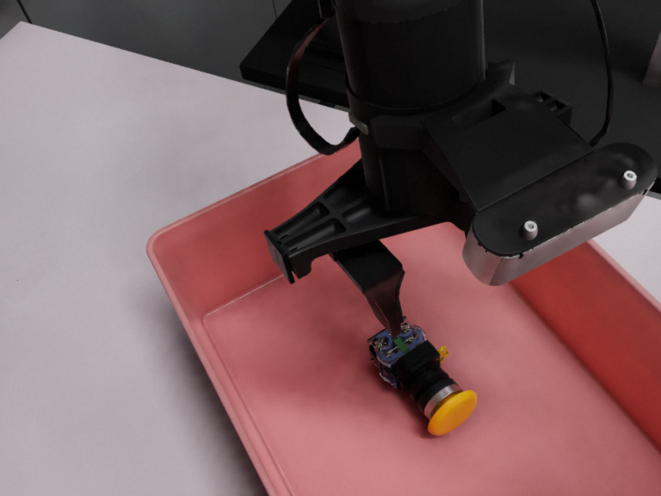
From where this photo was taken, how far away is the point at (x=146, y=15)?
0.980 metres, roughly.
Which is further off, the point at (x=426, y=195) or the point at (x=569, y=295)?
That's the point at (x=569, y=295).
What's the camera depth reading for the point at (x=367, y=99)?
Maybe 0.278 metres.
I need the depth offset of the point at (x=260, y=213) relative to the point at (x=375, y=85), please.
by 0.221 metres
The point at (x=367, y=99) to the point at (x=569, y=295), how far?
They're about 0.246 metres apart.
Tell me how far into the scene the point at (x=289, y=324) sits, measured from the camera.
The point at (x=289, y=324) sits about 0.519 metres away.
